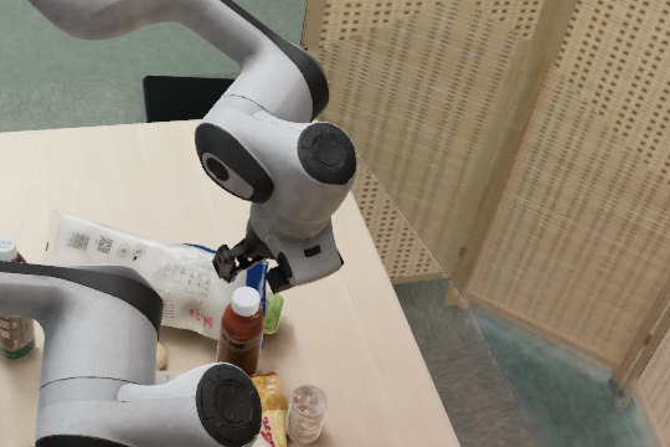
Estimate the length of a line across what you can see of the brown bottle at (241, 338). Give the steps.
True span ≈ 6.2 cm
Edges: (218, 335), (261, 342)
Apparent span = √((261 − 218)² + (342 − 335)²) = 44 px
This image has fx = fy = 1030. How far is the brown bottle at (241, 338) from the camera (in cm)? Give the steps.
Distance = focal length × true span ÷ apparent span = 1030 × 6.2 ÷ 44 = 145.1 cm
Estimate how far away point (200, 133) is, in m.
1.123
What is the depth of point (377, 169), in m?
2.331
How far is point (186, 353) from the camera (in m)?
1.571
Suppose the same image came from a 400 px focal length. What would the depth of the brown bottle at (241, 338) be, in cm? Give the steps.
Distance = focal length × true span ÷ apparent span = 400 × 6.2 ÷ 44 = 56.4 cm
